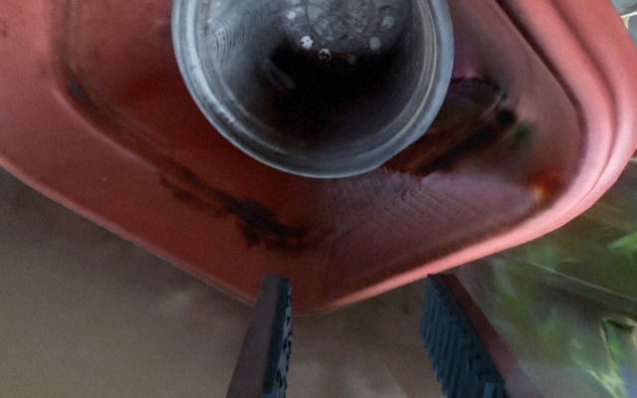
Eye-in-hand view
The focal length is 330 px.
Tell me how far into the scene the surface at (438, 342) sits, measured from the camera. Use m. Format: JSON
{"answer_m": 0.097}

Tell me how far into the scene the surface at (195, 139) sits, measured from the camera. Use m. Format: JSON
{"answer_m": 0.234}

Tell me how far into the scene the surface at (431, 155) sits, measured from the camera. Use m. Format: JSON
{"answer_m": 0.179}

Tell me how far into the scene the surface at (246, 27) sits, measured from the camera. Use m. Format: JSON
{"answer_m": 0.233}

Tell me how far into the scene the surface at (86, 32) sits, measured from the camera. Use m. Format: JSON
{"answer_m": 0.175}

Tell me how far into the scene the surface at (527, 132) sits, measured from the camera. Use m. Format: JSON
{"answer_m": 0.133}

